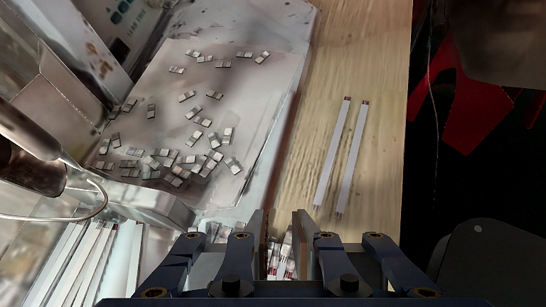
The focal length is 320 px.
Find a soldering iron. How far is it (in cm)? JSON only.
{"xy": [35, 139], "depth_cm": 13.1}
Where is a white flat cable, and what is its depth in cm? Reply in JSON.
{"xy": [134, 277], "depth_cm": 21.4}
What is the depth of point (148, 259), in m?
0.222
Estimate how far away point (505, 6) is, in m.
0.527
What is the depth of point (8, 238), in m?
0.194
